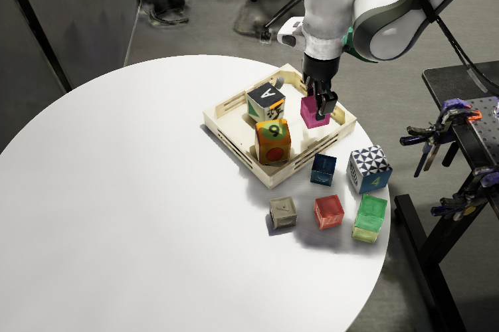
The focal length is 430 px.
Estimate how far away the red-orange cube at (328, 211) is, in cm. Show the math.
True size: about 7.4 cm
Endpoints: (325, 196), (332, 226)
Size in the image = sqrt((332 - 325)^2 + (226 - 196)^2) = 31 px
Depth = focal length * true size / size in the image = 430 * 7.4 / 31 = 102.6 cm
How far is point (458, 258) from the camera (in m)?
1.782
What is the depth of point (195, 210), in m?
1.025
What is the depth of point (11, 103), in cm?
136.9
